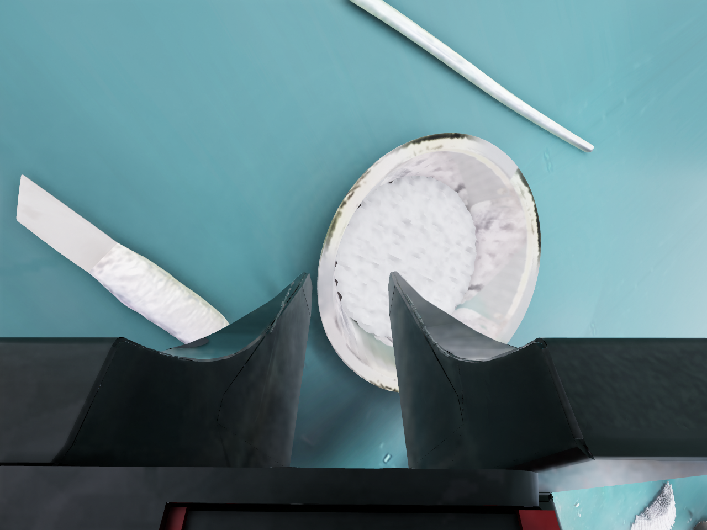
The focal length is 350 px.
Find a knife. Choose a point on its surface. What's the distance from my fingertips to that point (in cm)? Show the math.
Where the fingertips would meet: pixel (348, 268), depth ≈ 14.4 cm
Knife: pixel (140, 275), depth ≈ 15.3 cm
Ahead = object depth - fingertip depth = 15.3 - 14.4 = 0.9 cm
Right of the fingertips ≈ -9.0 cm
Down from the fingertips ≈ 0.3 cm
Distance = sqrt(ahead^2 + right^2 + down^2) = sqrt(0.9^2 + (-9.0)^2 + 0.3^2) = 9.0 cm
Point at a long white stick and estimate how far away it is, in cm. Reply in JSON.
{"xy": [426, 43], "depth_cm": 18.6}
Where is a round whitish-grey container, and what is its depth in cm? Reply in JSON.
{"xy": [468, 173], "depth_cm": 19.4}
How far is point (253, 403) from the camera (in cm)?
7.8
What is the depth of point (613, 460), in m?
0.029
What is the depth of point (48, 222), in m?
0.140
